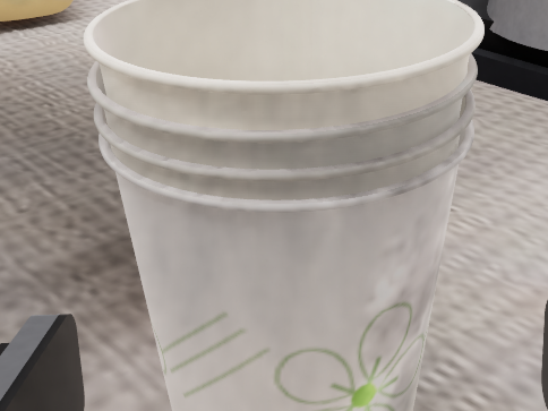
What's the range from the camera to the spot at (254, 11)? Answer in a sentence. Looking through the camera, the spot at (254, 11) is about 6.9 inches away.
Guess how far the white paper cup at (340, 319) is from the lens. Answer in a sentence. The range from the camera to the white paper cup at (340, 319) is 5.4 inches.
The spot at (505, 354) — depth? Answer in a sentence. The camera's distance to the spot at (505, 354) comes out to 8.6 inches.
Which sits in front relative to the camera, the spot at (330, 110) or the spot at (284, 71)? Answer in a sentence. The nearer to the camera, of the spot at (330, 110) and the spot at (284, 71), is the spot at (330, 110).
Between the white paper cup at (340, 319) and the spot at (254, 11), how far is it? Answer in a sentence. Measured point to point, the spot at (254, 11) and the white paper cup at (340, 319) are 2.9 inches apart.
